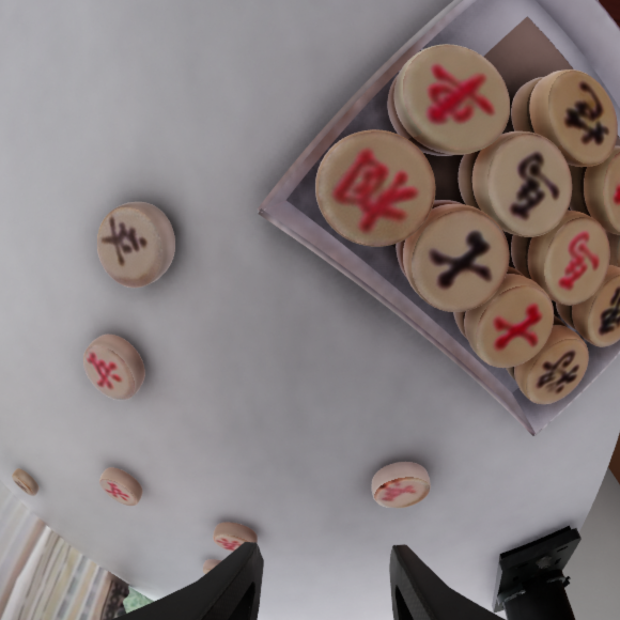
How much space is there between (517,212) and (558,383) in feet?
0.190

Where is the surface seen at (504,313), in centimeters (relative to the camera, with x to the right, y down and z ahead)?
(4.9, 0.0, 7.4)

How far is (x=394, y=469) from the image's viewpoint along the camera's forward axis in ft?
0.410

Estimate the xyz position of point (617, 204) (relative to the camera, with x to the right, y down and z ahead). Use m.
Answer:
(0.081, -0.030, 0.058)

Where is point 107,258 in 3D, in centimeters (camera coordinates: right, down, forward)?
(-6.4, -1.7, 9.0)

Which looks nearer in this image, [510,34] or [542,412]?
[510,34]

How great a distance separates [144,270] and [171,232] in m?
0.014

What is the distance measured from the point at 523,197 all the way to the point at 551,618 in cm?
32.4

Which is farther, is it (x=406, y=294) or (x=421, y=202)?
(x=406, y=294)

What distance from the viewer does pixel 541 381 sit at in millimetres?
82

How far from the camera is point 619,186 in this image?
56mm

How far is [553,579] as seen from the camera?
6.35 inches

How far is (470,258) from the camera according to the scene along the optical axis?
0.228 feet

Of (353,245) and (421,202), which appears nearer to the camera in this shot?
(421,202)

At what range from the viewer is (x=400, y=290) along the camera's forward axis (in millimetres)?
96

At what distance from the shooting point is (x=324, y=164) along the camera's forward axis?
6.5 cm

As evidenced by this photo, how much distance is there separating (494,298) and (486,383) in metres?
0.028

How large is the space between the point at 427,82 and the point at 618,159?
0.057 m

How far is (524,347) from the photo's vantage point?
0.078 m

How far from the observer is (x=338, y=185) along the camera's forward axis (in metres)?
0.066

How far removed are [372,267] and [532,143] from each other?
5.6 cm
